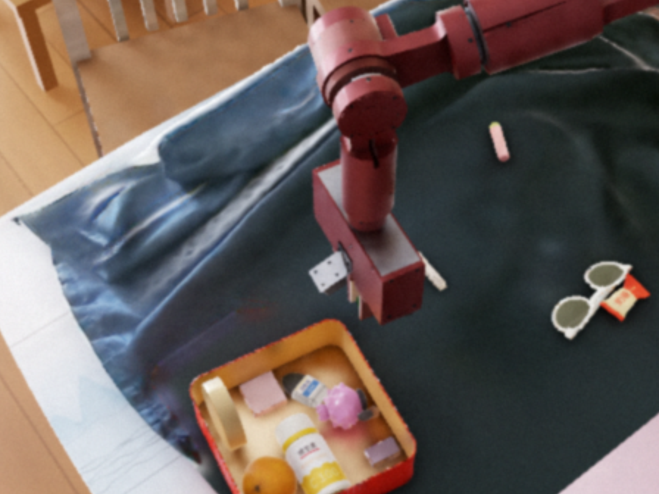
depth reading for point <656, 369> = 115 centimeters
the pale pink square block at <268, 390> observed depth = 112 centimeters
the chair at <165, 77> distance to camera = 177 centimeters
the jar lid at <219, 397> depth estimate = 105 centimeters
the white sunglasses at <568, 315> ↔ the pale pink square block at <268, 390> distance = 33 centimeters
